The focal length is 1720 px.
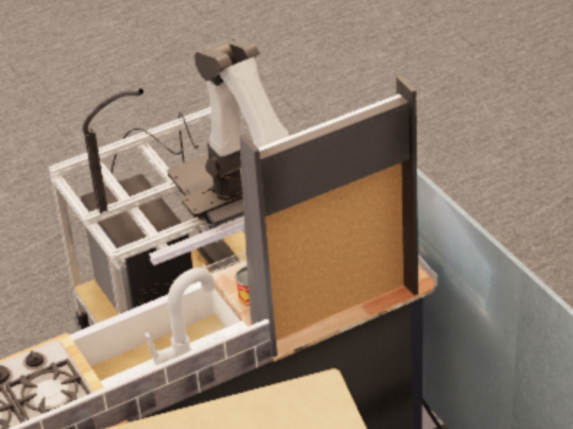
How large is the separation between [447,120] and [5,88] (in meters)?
1.301

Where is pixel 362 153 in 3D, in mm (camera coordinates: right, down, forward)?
(143, -114, 3228)

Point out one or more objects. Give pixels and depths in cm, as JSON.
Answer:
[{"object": "tap spout", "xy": [175, 317], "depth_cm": 330.3}]

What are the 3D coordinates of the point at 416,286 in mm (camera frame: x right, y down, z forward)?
(264, 148, 3504)

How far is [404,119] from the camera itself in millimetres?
3232

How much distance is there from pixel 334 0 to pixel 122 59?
0.693 m

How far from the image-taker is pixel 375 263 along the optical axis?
3.464 meters

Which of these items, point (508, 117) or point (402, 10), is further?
point (402, 10)

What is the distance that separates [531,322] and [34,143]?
1914mm

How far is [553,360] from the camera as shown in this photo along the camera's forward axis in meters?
3.396

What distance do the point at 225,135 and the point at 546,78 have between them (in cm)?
163.2

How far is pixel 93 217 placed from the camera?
12.374 feet

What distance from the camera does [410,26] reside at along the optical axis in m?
5.194

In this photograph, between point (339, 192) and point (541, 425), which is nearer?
point (339, 192)

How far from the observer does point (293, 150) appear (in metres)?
3.135

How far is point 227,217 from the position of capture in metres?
3.705

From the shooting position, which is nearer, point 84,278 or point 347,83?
point 84,278

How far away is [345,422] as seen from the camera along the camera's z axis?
3.003 meters
